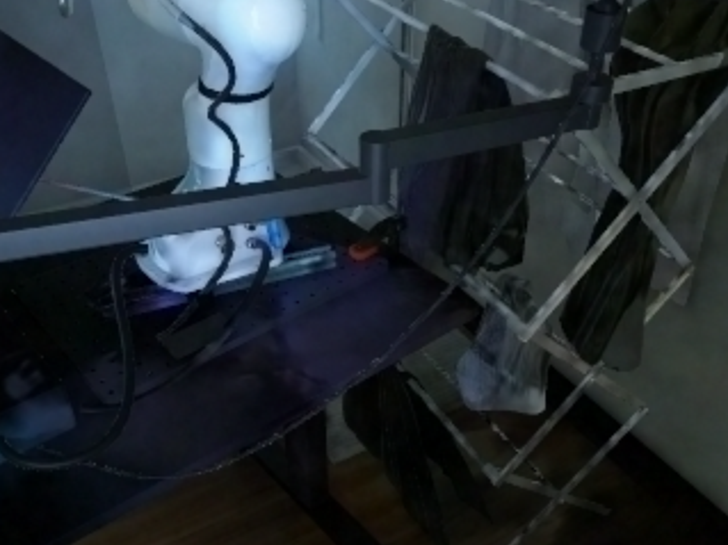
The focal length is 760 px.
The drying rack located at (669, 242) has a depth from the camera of 121.7 centimeters.
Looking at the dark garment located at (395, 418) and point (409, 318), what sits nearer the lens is point (409, 318).
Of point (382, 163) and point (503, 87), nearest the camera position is point (382, 163).
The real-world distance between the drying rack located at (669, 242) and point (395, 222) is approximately 44.1 centimeters.
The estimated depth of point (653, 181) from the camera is 109.0 centimeters.
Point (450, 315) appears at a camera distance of 105.7 centimeters.
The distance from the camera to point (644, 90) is 115.3 centimeters.
